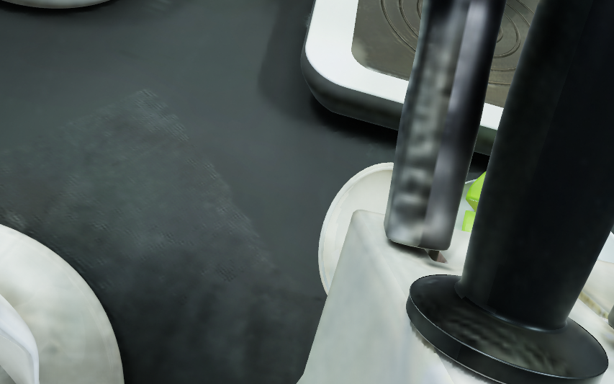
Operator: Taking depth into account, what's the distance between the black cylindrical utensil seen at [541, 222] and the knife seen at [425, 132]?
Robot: 1.4 inches
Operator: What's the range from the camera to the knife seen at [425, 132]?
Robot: 3.7 inches
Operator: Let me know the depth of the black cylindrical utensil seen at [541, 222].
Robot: 2.4 inches
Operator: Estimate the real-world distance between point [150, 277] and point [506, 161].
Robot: 6.5 inches
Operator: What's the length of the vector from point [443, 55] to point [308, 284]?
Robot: 5.6 inches
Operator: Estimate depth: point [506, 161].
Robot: 2.5 inches
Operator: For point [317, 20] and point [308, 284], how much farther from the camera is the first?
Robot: 1.8 inches
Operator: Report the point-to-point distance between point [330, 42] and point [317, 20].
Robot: 0.6 inches
